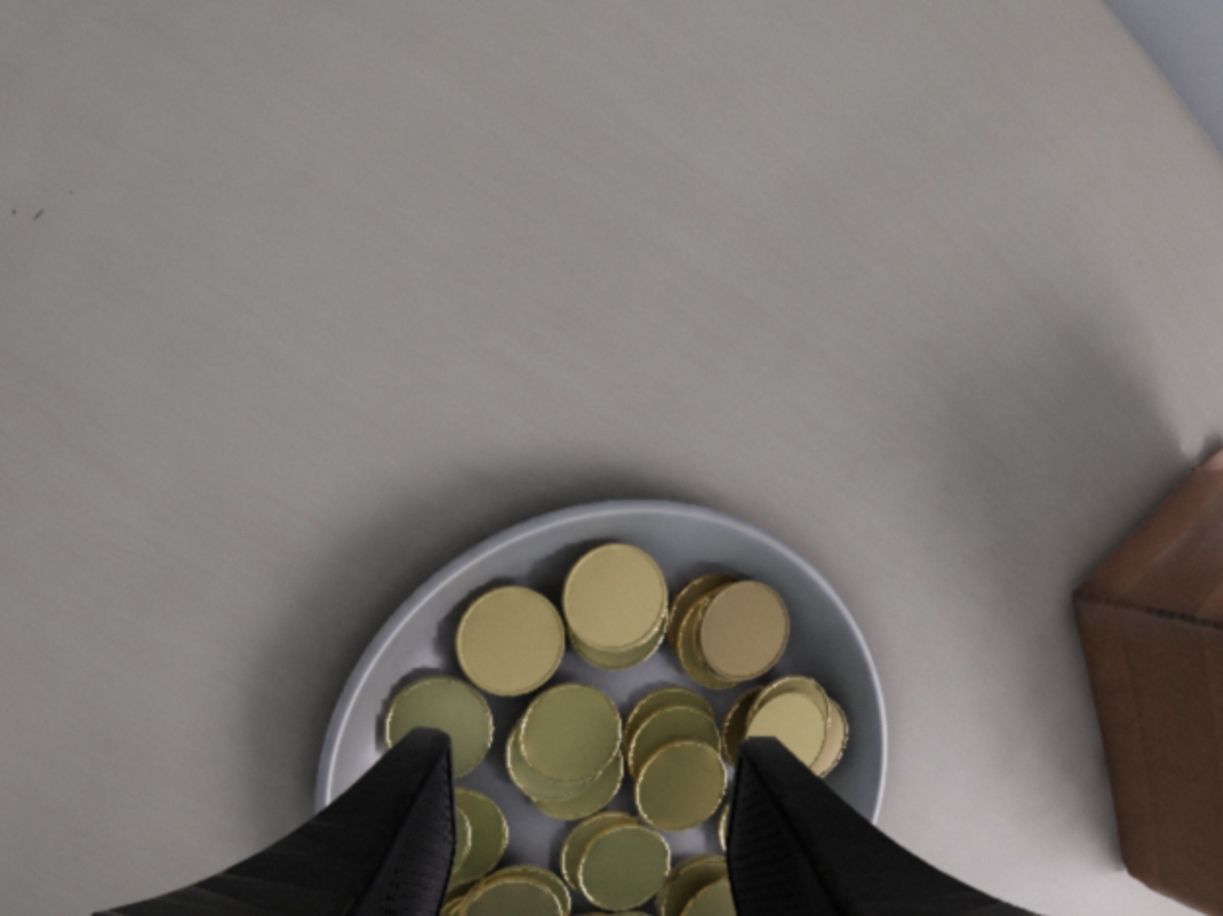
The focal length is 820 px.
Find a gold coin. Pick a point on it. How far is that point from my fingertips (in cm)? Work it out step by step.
Where the fingertips would meet: pixel (594, 782), depth ~ 12.4 cm
Gold coin: pixel (622, 614), depth ~ 25.3 cm
Forward = object depth - fingertip depth = 25.3 - 12.4 = 12.9 cm
Right of the fingertips ~ 0.8 cm
Down from the fingertips ~ -1.7 cm
Straight-line distance = sqrt(forward**2 + right**2 + down**2) = sqrt(12.9**2 + 0.8**2 + (-1.7)**2) = 13.0 cm
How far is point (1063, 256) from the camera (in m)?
0.316
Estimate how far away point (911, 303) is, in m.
0.290
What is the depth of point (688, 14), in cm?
25.2
